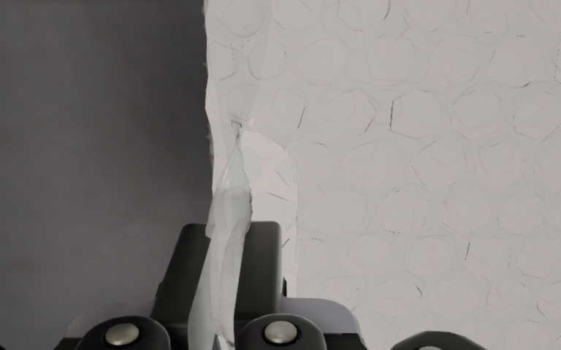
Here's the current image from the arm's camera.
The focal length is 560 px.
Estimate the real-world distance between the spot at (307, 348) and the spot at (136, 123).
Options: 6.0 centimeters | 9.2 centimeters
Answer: 9.2 centimeters
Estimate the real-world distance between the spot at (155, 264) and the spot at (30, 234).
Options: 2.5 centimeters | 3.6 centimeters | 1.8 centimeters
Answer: 3.6 centimeters
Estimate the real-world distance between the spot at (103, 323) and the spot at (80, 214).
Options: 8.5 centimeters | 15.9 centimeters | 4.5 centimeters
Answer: 8.5 centimeters
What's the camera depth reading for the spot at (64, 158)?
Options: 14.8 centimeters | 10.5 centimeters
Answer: 14.8 centimeters
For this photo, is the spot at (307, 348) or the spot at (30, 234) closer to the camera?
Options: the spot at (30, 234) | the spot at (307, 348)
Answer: the spot at (307, 348)
